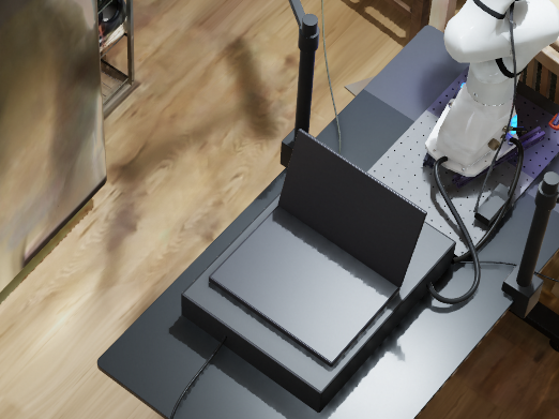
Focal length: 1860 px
From the viewpoint of this photo, the laptop at (342, 244) is 4.0 metres away.
Along the camera's viewing axis, the point at (55, 141) is 4.6 metres out.
The camera sees the point at (53, 72) at a depth of 4.4 metres.
Between the point at (127, 146) and the point at (447, 373), the lens is nearest to the point at (447, 373).
